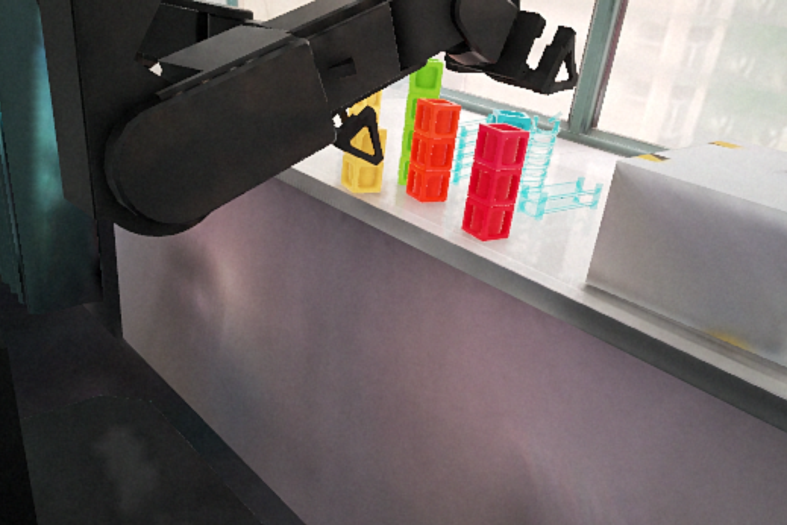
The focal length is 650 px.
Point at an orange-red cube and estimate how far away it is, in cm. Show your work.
Position in the image: (448, 116)
Endpoints: (415, 118), (459, 118)
Apparent size = 459 - 415 = 44 px
Physical size ≈ 6.0 cm
Distance = focal length * physical size / apparent size = 650 * 6.0 / 44 = 88.6 cm
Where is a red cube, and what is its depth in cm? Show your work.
Position in the image: (481, 220)
Endpoints: (463, 217), (510, 225)
Apparent size = sqrt((510 - 463)^2 + (225 - 217)^2) = 48 px
Physical size ≈ 6.0 cm
Distance = focal length * physical size / apparent size = 650 * 6.0 / 48 = 81.2 cm
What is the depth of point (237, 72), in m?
0.429
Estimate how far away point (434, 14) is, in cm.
56.7
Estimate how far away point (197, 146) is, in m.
0.426
